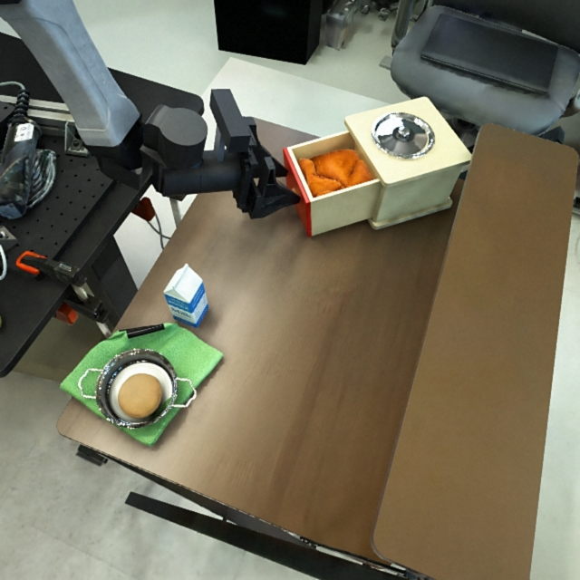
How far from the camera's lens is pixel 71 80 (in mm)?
555

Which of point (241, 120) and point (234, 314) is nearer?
point (241, 120)

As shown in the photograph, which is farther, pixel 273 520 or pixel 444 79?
pixel 444 79

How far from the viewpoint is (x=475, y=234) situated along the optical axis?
0.660 meters

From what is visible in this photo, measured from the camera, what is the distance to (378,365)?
2.292 feet

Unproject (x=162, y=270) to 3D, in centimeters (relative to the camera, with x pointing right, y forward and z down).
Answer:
(-19.4, 76.1, -3.0)

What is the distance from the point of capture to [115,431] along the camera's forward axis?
639mm

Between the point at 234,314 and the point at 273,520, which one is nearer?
the point at 273,520

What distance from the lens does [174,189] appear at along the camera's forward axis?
65.6cm

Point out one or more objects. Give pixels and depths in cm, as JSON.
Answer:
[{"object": "silver metal pot", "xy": [144, 359], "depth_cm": 66.5}, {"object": "wooden box", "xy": [420, 177], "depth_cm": 73.6}, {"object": "potato", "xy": [140, 398], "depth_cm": 61.8}, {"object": "silver pot lid", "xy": [389, 139], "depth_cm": 76.1}, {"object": "laptop", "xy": [461, 35], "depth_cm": 146.0}]

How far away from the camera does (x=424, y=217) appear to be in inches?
32.78

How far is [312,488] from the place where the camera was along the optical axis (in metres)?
0.615

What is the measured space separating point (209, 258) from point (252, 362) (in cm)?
18.4

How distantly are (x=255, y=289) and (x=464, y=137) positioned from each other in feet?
4.221

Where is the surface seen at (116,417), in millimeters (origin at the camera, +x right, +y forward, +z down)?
(-220, 633, 161)

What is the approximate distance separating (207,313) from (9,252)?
0.312 metres

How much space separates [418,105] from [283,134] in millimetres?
246

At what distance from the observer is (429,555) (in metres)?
0.469
